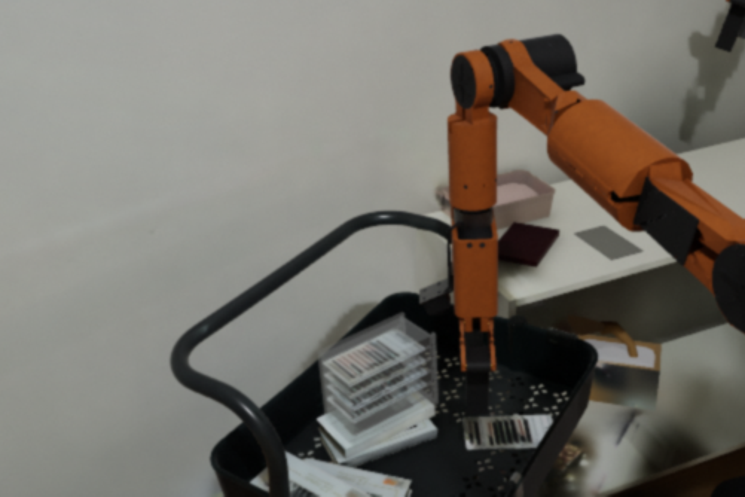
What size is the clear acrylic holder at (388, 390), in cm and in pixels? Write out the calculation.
Actual span ≈ 13.3 cm
Edges: (324, 405), (437, 353)
Span in the image = √((437 - 324)² + (405 - 353)²) = 124 px
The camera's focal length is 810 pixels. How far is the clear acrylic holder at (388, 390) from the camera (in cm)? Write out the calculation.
Distance = focal length · actual span / span in the image = 810 · 13.3 / 124 = 86.9 cm
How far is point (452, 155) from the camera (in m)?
0.716
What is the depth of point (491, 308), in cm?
74.7
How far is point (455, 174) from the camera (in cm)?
72.1
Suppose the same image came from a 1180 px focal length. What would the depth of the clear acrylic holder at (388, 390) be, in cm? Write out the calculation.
Distance = focal length · actual span / span in the image = 1180 · 13.3 / 124 = 126.6 cm
